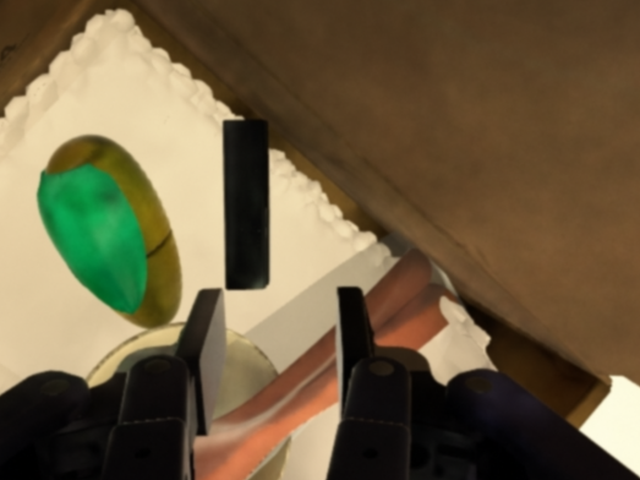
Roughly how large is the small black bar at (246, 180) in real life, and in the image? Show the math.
Real size ≈ 6.8 cm
Endpoints: (245, 119), (248, 290)
Size in pixels = √((248 − 245)² + (290 − 119)²) = 171 px
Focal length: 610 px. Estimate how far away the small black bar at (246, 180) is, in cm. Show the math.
Distance = focal length × real size ÷ size in pixels = 610 × 6.8 ÷ 171 = 24.3 cm
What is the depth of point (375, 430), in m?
0.098
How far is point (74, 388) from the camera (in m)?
0.116
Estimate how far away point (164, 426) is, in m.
0.098
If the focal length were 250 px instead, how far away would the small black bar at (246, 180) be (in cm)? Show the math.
Distance = focal length × real size ÷ size in pixels = 250 × 6.8 ÷ 171 = 9.9 cm
